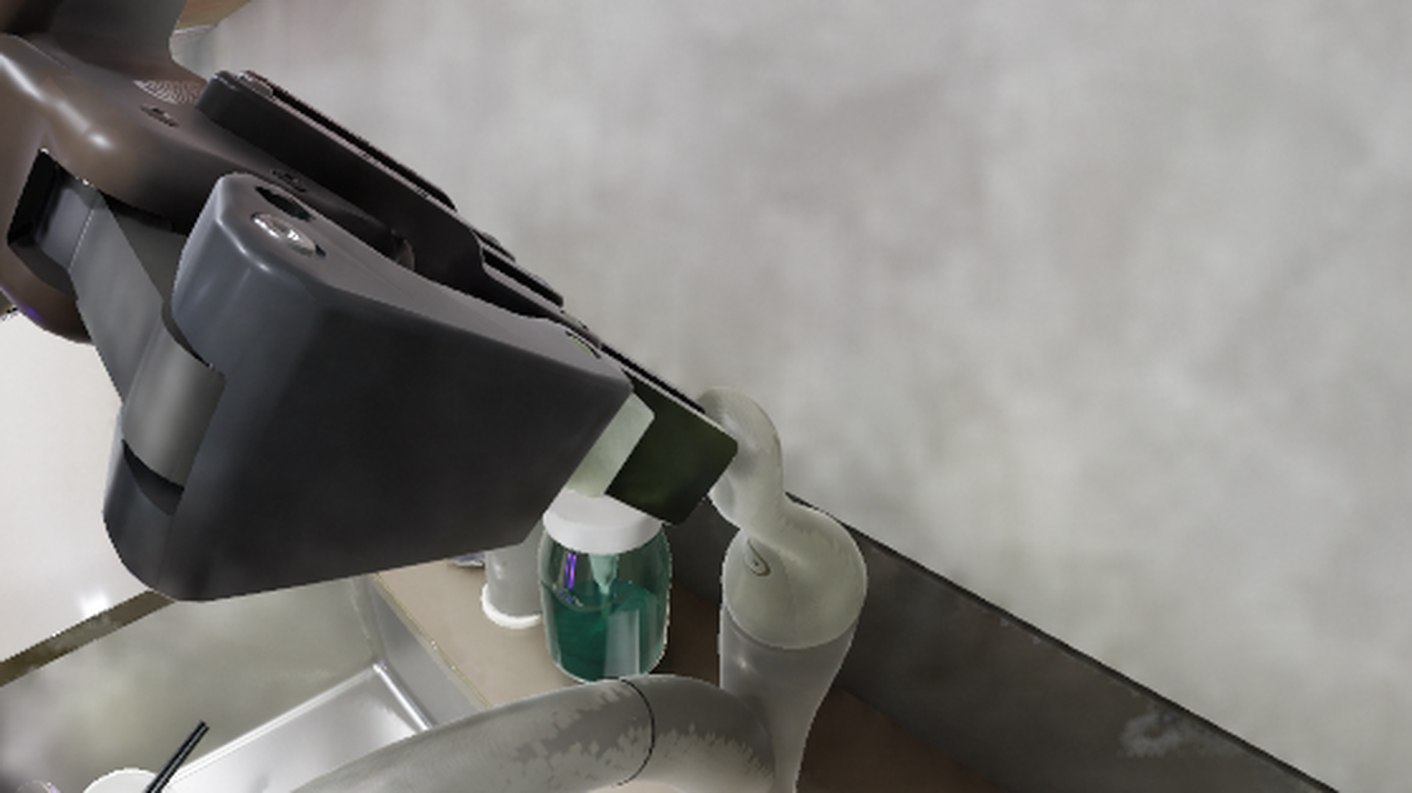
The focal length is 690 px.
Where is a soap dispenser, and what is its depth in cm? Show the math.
Position in the image: (604, 617)
Endpoints: (543, 607), (669, 605)
Size in pixels = sqrt((669 - 543)^2 + (607 - 605)^2) = 126 px
True size ≈ 6.4 cm
Depth = focal length * true size / size in pixels = 690 * 6.4 / 126 = 35.0 cm
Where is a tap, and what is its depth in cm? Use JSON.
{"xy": [799, 678], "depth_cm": 21.8}
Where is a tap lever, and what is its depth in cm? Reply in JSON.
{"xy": [769, 574], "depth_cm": 19.3}
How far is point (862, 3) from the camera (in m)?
0.225
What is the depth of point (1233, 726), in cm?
20.6
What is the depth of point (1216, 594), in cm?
20.3
